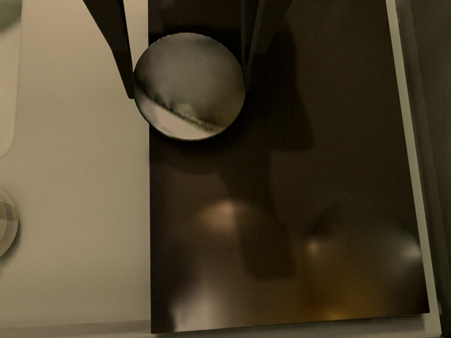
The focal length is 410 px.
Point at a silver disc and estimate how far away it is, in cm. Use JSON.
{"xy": [179, 102], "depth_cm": 24.8}
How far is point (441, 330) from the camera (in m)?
0.29
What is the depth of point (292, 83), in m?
0.29
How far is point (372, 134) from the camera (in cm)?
29.0
